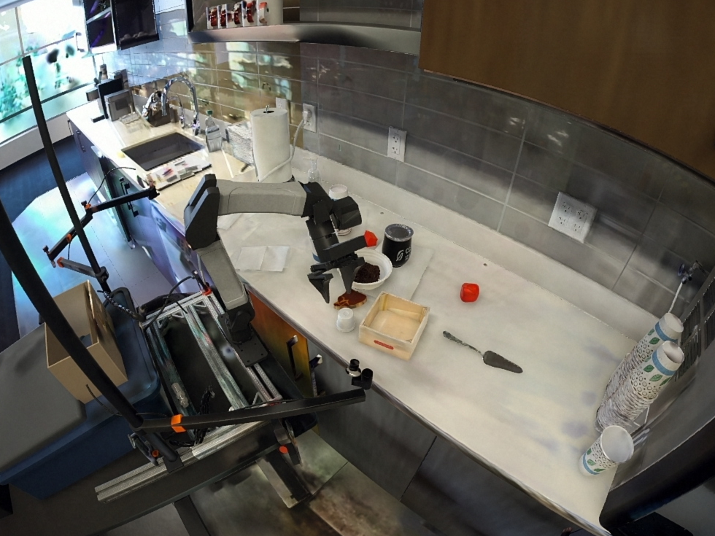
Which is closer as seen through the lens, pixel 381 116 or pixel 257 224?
pixel 381 116

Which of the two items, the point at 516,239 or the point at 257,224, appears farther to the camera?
the point at 257,224

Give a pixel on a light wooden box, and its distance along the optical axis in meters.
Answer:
(403, 321), 0.943 meters

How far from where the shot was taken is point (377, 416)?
3.052ft

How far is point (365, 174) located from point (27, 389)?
50.90 inches

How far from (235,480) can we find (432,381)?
109.4 cm

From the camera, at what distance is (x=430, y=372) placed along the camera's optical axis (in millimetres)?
829

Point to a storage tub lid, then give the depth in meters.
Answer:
[25,392], 0.572 meters

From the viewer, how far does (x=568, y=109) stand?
485 millimetres

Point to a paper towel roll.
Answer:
(269, 144)

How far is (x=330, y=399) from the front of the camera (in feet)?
2.053

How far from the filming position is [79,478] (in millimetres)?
593

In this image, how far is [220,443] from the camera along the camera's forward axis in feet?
2.364

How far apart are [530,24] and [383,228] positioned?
878mm

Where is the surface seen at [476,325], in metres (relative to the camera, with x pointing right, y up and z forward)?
(0.321, -0.155, 0.941)

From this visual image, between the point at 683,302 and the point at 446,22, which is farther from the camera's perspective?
the point at 683,302

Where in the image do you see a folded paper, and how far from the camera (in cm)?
(282, 254), 114.0 cm

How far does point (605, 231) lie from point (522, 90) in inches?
21.52

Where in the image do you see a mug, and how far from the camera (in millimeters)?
(273, 14), 910 millimeters

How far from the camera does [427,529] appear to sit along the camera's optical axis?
1.206m

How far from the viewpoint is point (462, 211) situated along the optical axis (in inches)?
45.34

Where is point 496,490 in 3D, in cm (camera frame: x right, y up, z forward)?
(33.2, -53.1, 71.8)
